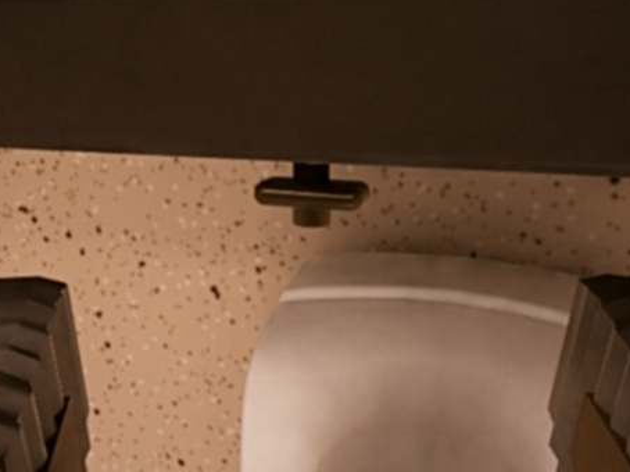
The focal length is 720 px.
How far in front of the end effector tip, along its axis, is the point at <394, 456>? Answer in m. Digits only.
0.255
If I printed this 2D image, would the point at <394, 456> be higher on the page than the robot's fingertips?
no
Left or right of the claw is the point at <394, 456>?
right
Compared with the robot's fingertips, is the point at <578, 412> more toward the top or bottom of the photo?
bottom
